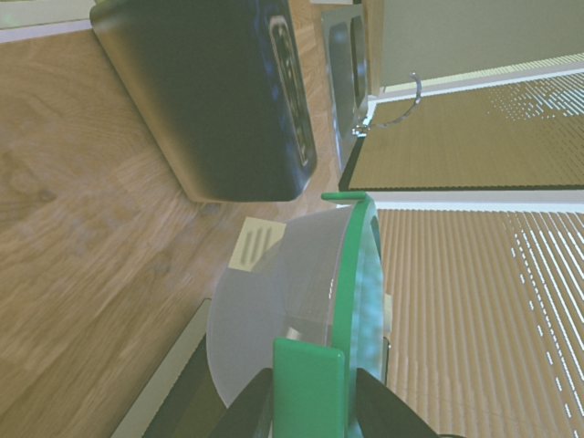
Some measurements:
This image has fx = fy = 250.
distance camera to the black toaster at (x=208, y=88) (cm): 22.1
depth at point (x=78, y=252) (cm): 22.4
the tap spout at (x=417, y=79) distance from lens (cm): 112.4
viewer distance to point (x=234, y=105) (cm): 22.3
measured depth of point (x=117, y=313) (cm): 25.7
d(the tap spout at (x=417, y=79), point (x=10, y=223)) (cm): 136.3
est. distance the black toaster at (x=208, y=88) to point (x=78, y=252) (cm): 18.5
depth of point (x=10, y=434) (cm): 18.9
